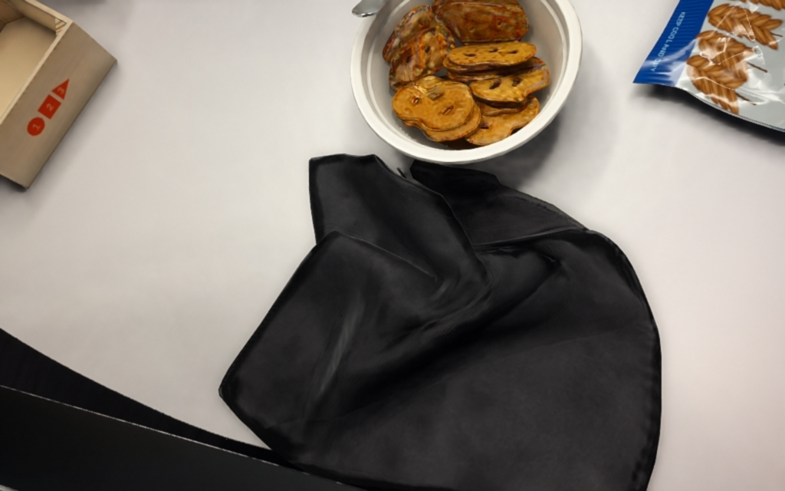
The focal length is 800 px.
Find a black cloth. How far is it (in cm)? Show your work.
Location: (408, 309)
Opposite edges: (269, 308), (661, 356)
Apparent size = √((661 − 269)² + (356 − 308)²) = 395 px
Real size ≈ 26.5 cm
Depth = focal length × real size / apparent size = 800 × 26.5 / 395 = 53.7 cm
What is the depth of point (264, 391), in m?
0.551
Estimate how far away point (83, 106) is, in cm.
66.7
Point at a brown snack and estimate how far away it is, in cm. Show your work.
Location: (470, 14)
Opposite edges: (438, 23), (528, 23)
Apparent size = 528 − 438 = 90 px
Real size ≈ 6.3 cm
Depth = focal length × real size / apparent size = 800 × 6.3 / 90 = 56.0 cm
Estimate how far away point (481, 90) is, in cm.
53.7
